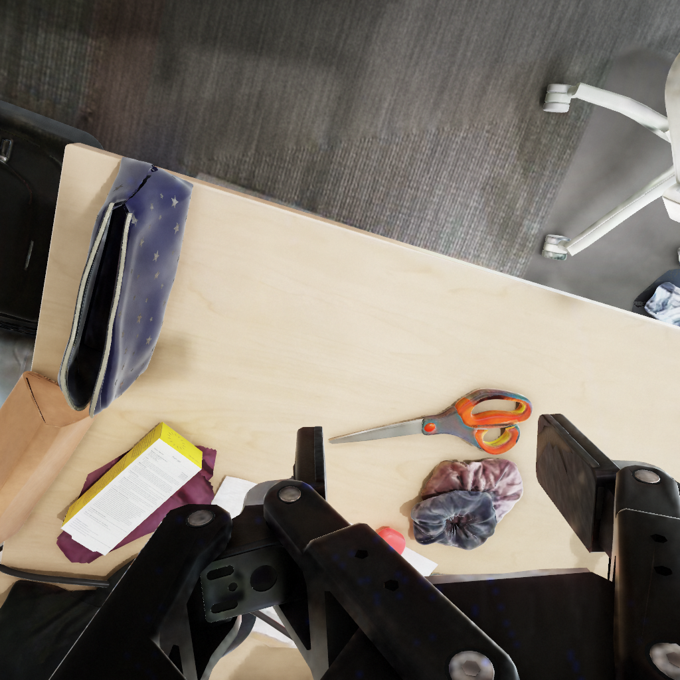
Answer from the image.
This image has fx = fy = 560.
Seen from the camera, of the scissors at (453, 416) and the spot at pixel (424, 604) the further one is the scissors at (453, 416).
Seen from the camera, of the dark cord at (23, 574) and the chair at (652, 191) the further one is the chair.
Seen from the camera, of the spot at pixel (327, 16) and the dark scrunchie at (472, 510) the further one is the spot at pixel (327, 16).
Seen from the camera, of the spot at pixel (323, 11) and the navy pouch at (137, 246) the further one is the spot at pixel (323, 11).
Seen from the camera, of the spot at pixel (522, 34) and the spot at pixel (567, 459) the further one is the spot at pixel (522, 34).
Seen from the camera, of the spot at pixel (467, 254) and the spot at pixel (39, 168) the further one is the spot at pixel (467, 254).
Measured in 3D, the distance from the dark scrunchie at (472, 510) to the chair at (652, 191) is 93.5 centimeters.
